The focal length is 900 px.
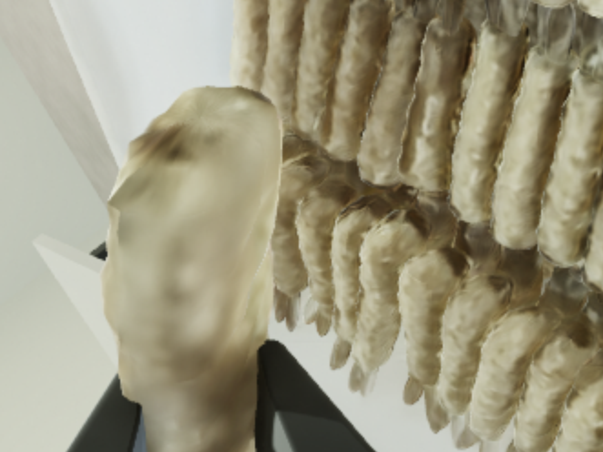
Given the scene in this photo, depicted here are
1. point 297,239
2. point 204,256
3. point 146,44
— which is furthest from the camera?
point 297,239

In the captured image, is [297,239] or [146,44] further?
[297,239]

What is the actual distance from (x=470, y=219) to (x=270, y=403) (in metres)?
0.222

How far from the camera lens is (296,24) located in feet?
1.062

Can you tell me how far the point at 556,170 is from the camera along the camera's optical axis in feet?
0.873

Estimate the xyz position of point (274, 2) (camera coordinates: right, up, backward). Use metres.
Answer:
(-0.010, 0.079, -0.320)

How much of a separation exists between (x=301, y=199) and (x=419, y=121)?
0.071m

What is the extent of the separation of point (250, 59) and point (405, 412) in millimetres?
162

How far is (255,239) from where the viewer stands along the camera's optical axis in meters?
0.091

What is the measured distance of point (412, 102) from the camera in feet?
0.978

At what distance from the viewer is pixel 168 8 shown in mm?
337

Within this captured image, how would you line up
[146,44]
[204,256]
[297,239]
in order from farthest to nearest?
[297,239], [146,44], [204,256]

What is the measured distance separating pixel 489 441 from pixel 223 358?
0.892 ft

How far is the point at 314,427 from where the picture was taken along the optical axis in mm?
85

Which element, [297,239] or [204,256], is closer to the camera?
[204,256]

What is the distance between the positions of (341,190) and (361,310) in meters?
0.047

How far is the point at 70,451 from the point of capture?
0.279ft

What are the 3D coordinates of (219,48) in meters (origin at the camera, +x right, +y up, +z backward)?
(-0.034, 0.072, -0.364)

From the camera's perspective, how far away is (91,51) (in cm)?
32.3

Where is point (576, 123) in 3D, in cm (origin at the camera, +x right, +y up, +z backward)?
(7.3, 2.8, -25.4)

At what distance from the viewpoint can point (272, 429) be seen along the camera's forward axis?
0.093 meters

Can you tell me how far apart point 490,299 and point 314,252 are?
76 millimetres
